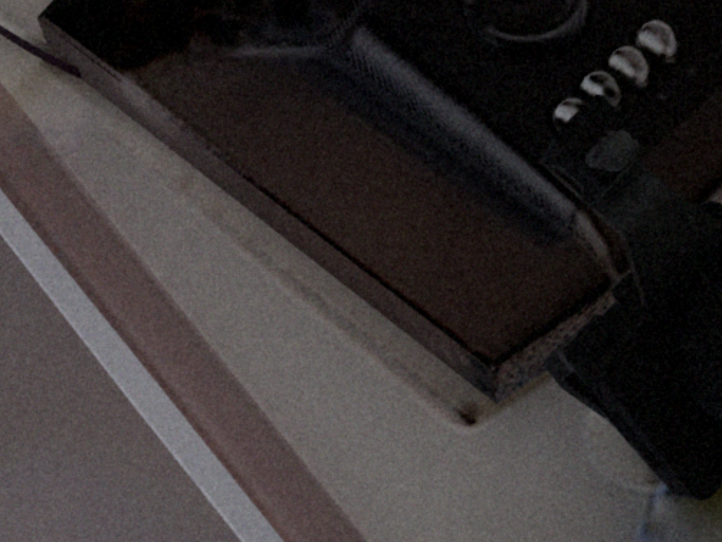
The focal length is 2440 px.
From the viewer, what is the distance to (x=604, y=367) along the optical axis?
845 mm

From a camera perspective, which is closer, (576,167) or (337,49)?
(576,167)

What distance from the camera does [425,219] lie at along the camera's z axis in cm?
107.7

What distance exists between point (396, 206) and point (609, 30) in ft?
0.402

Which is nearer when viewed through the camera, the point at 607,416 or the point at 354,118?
the point at 607,416

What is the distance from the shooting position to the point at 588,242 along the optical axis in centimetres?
105.4

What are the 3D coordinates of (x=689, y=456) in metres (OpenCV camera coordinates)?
(0.116, 0.066, 0.861)

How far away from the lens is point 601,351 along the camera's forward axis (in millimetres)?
865

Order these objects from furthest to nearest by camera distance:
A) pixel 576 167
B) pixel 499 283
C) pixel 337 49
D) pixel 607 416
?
pixel 337 49 > pixel 499 283 > pixel 607 416 > pixel 576 167

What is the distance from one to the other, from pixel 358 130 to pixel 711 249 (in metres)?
0.281

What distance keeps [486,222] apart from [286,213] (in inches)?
3.66

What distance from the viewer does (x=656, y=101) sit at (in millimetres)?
1070

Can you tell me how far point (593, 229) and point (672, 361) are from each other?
0.199 m

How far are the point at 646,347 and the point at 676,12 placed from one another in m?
0.280

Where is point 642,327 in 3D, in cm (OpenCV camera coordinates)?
(9.8, 2.0, 85.2)

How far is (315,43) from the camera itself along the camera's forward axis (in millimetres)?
1135

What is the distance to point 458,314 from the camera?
1052mm

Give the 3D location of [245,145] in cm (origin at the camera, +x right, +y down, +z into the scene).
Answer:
(-5.3, -5.7, 111.4)

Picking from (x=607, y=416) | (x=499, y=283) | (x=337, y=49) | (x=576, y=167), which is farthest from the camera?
(x=337, y=49)

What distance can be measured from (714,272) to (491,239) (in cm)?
21.6

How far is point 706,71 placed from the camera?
1.079 m

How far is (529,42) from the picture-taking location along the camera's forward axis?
41.90 inches

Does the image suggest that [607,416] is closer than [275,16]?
Yes
